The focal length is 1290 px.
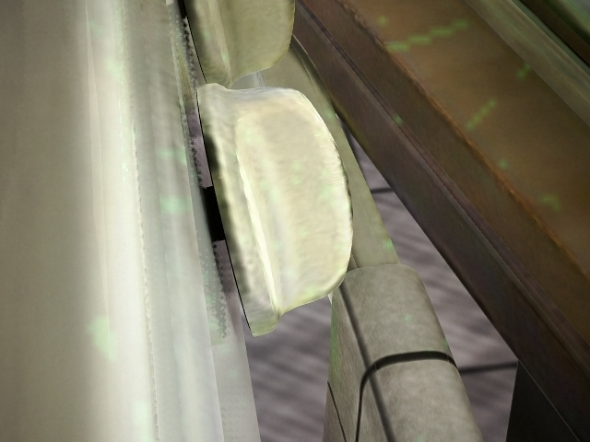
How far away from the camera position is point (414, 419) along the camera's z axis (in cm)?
31.2

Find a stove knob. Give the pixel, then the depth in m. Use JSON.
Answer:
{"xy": [295, 184], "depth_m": 0.271}

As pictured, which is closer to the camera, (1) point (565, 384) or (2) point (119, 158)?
(2) point (119, 158)

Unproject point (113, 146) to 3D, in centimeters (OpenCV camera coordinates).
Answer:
(-2.5, -1.0, 17.5)

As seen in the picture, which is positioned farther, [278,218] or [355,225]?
[355,225]

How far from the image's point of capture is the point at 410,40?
15.97 inches

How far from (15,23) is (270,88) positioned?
7.9 centimetres

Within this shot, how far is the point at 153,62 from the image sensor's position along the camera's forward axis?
254 millimetres

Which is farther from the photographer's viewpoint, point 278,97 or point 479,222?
point 479,222

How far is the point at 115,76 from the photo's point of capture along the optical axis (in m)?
0.189

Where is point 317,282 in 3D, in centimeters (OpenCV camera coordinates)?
(0.5, 1.4, 28.5)

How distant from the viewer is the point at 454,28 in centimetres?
41.1

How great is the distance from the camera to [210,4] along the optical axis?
0.325 meters

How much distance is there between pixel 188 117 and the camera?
0.266 m

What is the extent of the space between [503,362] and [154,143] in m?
1.178

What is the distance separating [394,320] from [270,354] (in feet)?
3.469

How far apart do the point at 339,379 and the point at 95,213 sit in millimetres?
208

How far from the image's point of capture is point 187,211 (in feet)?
0.731
